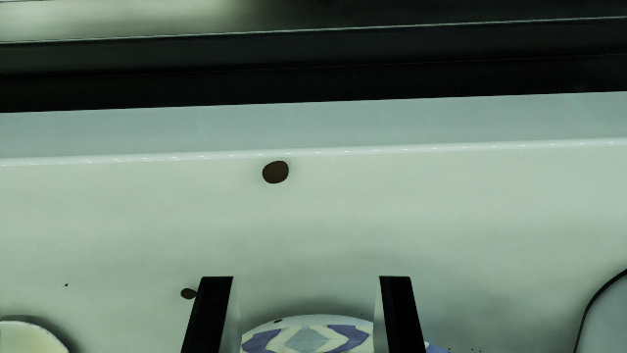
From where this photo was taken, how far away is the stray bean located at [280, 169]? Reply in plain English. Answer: The estimated depth of the stray bean located at [280, 169] from the camera is 17.2 centimetres.
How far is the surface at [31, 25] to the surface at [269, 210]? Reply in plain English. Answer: In the real scene, the surface at [31, 25] and the surface at [269, 210] are separated by 12.2 centimetres, point to point.
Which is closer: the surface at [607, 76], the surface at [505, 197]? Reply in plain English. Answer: Between the surface at [505, 197] and the surface at [607, 76], the nearer to the camera turns out to be the surface at [505, 197].
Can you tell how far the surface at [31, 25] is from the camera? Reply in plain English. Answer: From where the picture was taken, the surface at [31, 25] is about 20.1 centimetres away.
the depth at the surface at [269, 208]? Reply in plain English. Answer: The distance from the camera to the surface at [269, 208] is 18.6 centimetres.
